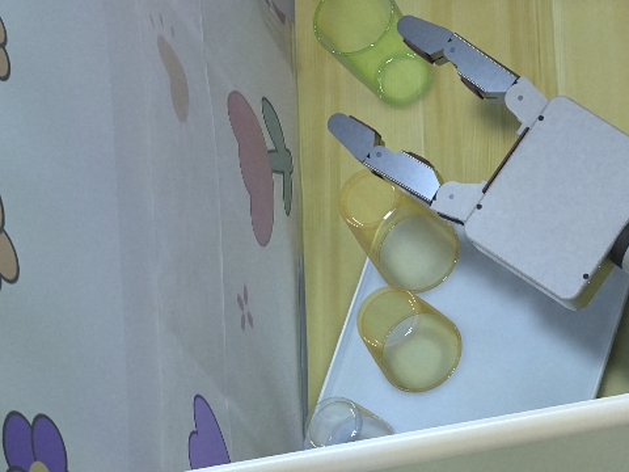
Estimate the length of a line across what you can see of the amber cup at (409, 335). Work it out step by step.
True size ≈ 7.8 cm
Opposite edges: (374, 360), (442, 314)
Apparent size = √((442 - 374)² + (360 - 314)²) = 82 px
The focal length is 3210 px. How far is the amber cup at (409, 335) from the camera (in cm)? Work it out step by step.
Depth = focal length · true size / apparent size = 3210 · 7.8 / 82 = 305.3 cm
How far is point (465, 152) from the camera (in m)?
3.09
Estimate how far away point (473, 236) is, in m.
2.83
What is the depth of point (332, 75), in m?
3.18
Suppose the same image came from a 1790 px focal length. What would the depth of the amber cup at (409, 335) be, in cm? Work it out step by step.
Depth = focal length · true size / apparent size = 1790 · 7.8 / 82 = 170.3 cm
